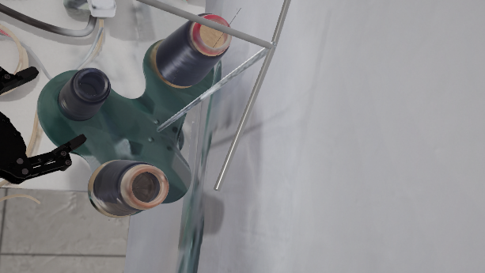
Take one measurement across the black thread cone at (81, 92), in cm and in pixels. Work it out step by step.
Actual span ≈ 4.2 cm
Edge pixels: (67, 81), (100, 106)
Span in pixels = √((100 - 67)² + (106 - 81)²) = 41 px
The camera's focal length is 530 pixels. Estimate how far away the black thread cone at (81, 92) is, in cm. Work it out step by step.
Depth = focal length × actual span / span in pixels = 530 × 4.2 / 41 = 54.3 cm
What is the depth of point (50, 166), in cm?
50.6
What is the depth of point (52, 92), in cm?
64.8
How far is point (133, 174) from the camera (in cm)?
51.1
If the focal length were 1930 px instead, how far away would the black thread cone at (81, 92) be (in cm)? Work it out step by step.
Depth = focal length × actual span / span in pixels = 1930 × 4.2 / 41 = 197.7 cm
